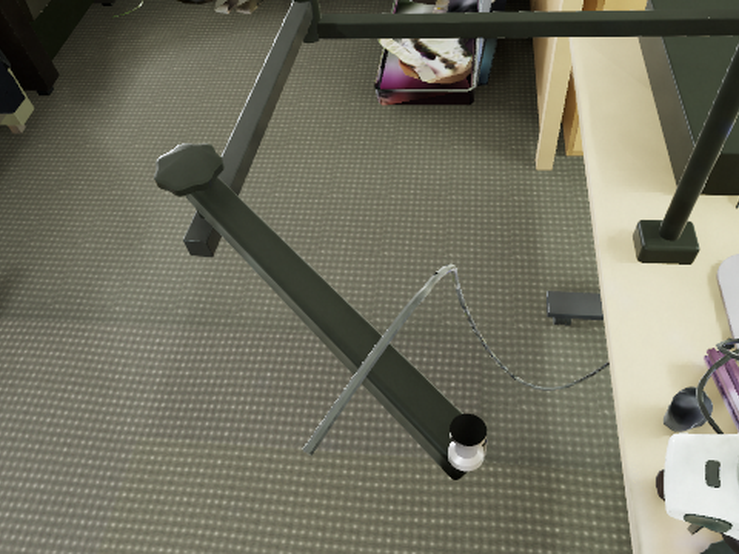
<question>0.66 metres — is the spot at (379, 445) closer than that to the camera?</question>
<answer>Nope.</answer>
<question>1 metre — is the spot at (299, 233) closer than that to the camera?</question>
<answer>Nope.</answer>
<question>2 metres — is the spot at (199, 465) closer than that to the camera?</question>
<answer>Yep.</answer>
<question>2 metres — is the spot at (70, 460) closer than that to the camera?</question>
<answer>Yep.</answer>
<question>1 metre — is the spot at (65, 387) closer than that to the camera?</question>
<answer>Nope.</answer>
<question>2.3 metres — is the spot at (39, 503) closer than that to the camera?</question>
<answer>Yep.</answer>
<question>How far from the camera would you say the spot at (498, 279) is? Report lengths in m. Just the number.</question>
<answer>1.89</answer>
